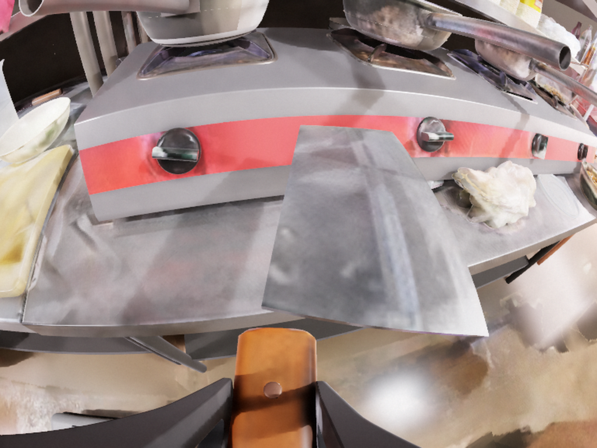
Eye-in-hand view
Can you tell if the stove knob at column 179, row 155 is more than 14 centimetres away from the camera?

Yep.

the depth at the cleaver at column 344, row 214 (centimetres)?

Approximately 14.4 centimetres.

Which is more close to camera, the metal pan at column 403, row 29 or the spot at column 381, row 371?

The metal pan at column 403, row 29.

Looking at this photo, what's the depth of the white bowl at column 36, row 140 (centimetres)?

Approximately 31.2 centimetres.

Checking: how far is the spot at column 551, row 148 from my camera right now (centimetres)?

Approximately 39.4 centimetres.

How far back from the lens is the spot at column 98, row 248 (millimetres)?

Approximately 265 millimetres.

